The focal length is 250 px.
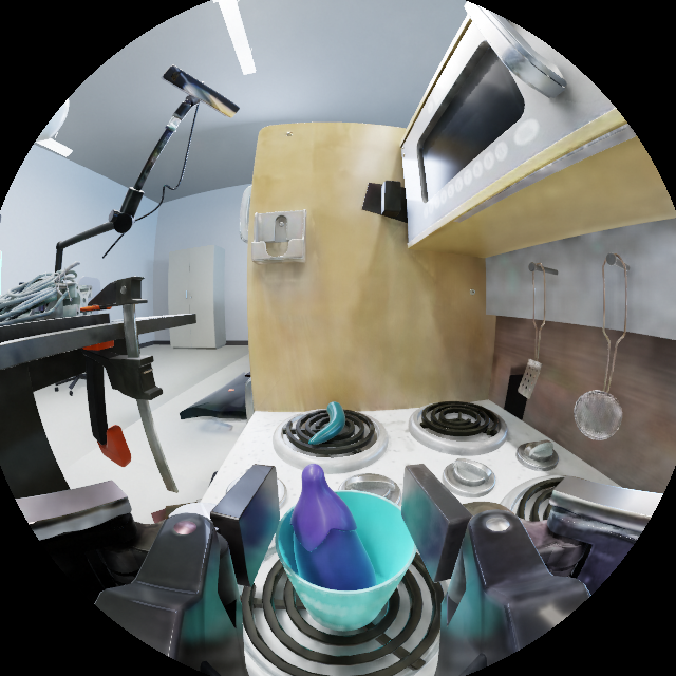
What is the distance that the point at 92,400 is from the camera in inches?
7.51

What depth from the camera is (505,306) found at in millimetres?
295

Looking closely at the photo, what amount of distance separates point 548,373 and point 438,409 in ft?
0.523

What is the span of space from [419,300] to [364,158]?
0.758 feet

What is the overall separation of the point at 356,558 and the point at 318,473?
0.123ft

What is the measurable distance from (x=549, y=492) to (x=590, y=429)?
6.2cm

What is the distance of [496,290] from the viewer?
1.024 feet

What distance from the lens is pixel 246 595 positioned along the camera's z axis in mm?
70

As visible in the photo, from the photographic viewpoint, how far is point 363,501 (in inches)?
3.43

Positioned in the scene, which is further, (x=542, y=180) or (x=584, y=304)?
(x=584, y=304)

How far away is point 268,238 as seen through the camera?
30.8 centimetres

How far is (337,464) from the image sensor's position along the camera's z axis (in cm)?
21.2

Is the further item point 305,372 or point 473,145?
point 305,372

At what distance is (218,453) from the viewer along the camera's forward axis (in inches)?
41.62

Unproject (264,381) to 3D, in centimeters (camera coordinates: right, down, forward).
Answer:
(-10.5, 6.3, 34.3)

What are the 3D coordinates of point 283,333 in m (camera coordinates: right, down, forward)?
(-0.074, -0.007, 0.335)

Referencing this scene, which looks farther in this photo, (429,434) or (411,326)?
(411,326)
